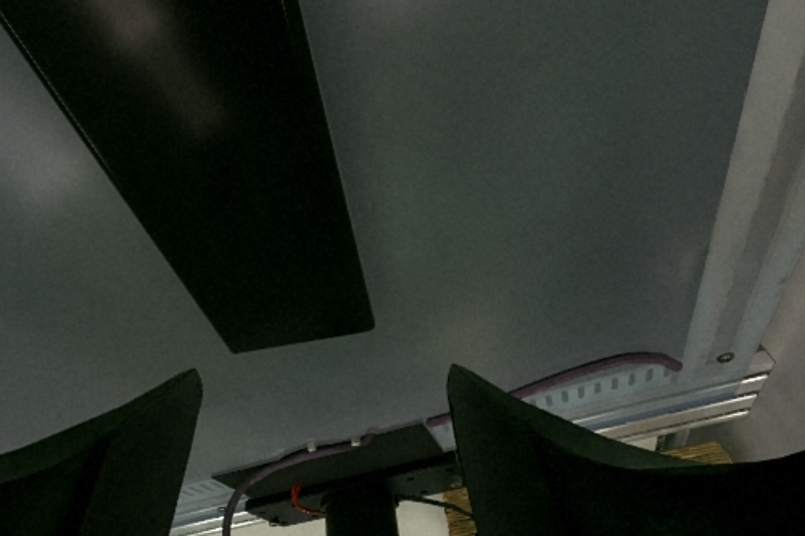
How far ahead of the fingertips, in the direction they point, is the cable located at 631,359? Answer: Around 66 millimeters.
What lateral correction lines the TCP up with the cable located at 631,359? Answer: Right by 173 millimeters.
Which one are the fingertips closer to: the black rectangular slab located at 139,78 or the spot at pixel 411,472? Answer: The black rectangular slab.
How far does the TCP still need to travel forward to reach the level of the spot at pixel 202,45? Answer: Around 47 millimeters.
